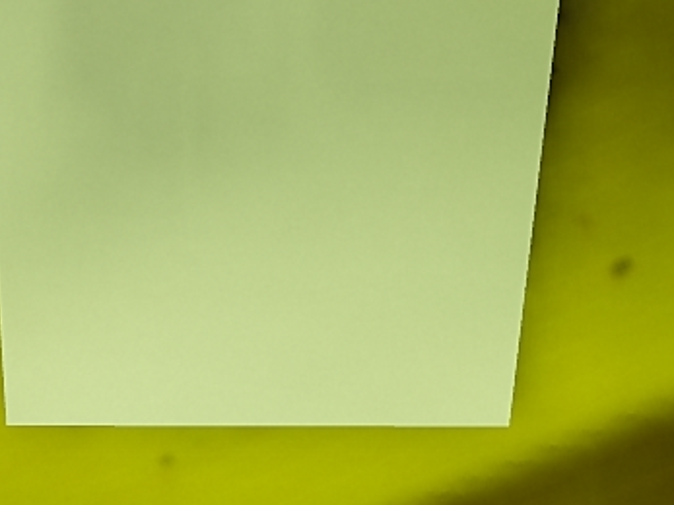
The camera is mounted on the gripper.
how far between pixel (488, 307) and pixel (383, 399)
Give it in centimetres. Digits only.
2.1
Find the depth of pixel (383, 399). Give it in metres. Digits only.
0.201
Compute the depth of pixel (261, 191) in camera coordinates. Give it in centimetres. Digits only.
18.3
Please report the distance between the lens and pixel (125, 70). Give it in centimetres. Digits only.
17.3
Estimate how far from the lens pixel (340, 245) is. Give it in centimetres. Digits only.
18.9
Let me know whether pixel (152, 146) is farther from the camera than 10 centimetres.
yes
